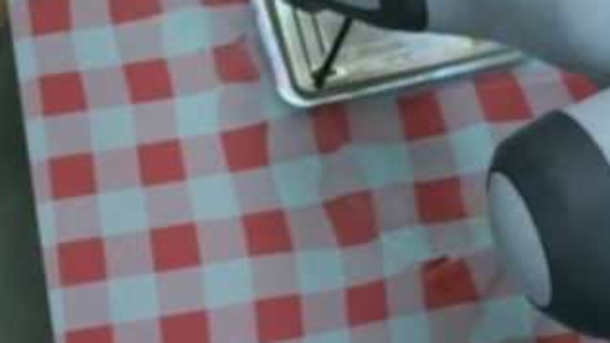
Can you tell how far the point at (268, 33) is from the camera? Give it in feet.
=> Approximately 4.0 ft
Can you tell how far the point at (472, 97) is from the camera? Give it in feet.
=> Approximately 4.0 ft
Can you tell how far the point at (295, 207) is from the camera? Give it in feet.
=> Approximately 3.9 ft
Can you tell how far the point at (326, 87) is from the camera? Give it in feet.
=> Approximately 4.0 ft
Can you tell how far the point at (156, 0) is from the camera? Give it in feet.
=> Approximately 4.1 ft
Can you tell how far the point at (401, 151) is from the camera? Give it in feet.
=> Approximately 3.9 ft
What distance separates the point at (231, 135) from the camera? Give it in feet.
=> Approximately 3.9 ft
